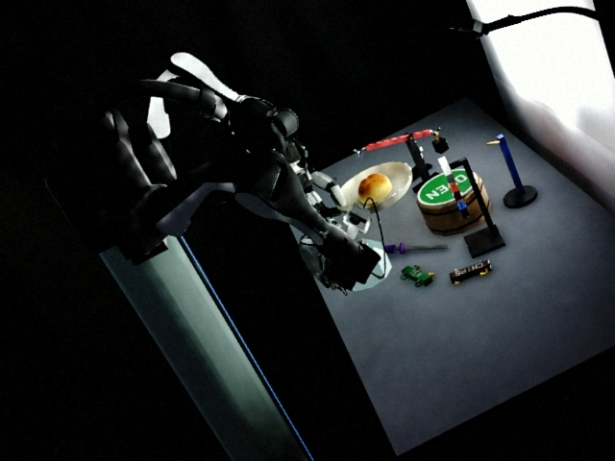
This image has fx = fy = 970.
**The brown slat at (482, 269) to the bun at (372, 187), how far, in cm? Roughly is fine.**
38 centimeters

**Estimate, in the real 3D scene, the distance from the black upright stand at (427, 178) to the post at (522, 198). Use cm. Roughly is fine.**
27 centimeters

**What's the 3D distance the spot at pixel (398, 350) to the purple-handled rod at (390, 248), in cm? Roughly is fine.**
34 centimeters

